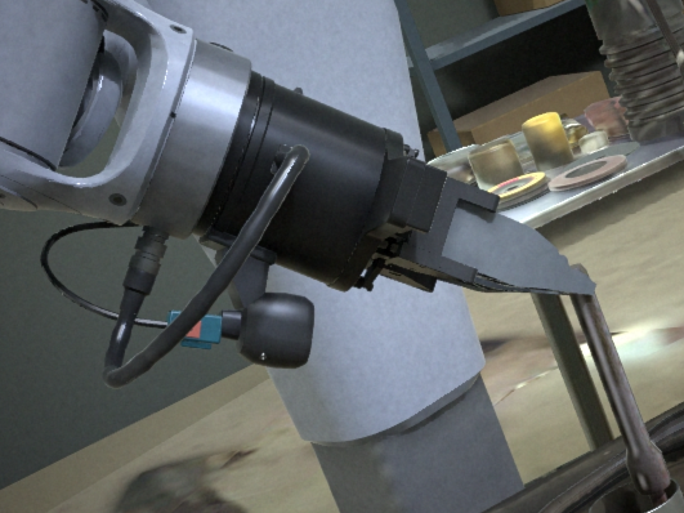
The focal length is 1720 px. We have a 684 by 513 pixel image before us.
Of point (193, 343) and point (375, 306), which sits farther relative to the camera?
point (375, 306)

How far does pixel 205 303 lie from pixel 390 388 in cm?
69.2

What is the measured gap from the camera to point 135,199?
0.65 meters

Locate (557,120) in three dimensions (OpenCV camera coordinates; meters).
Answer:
(0.326, -0.206, 2.605)

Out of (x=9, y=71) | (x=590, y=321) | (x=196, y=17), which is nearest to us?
(x=9, y=71)

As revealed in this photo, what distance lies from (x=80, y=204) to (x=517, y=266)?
17.2 cm

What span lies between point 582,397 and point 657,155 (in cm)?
35.5

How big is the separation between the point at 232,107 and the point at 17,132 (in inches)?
3.13

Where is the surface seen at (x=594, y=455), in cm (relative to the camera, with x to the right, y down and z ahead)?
(17.6, 13.8, 119.3)

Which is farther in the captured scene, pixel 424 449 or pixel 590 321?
pixel 424 449

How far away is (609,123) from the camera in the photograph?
2.66 m

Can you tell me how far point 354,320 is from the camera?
1.28 meters

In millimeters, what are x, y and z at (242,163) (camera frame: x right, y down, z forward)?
(-37, -35, 651)

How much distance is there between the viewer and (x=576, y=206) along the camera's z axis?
2.36 meters

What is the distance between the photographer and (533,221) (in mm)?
2344

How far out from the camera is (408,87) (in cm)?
132.2

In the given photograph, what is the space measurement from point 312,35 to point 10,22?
25.31 inches

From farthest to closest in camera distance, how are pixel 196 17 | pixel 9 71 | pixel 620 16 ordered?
pixel 620 16
pixel 196 17
pixel 9 71

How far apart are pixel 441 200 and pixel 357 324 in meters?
0.62

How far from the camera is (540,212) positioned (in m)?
2.35

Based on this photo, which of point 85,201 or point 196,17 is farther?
point 196,17

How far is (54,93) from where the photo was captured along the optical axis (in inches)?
25.37

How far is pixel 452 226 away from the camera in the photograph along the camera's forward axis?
26.38 inches
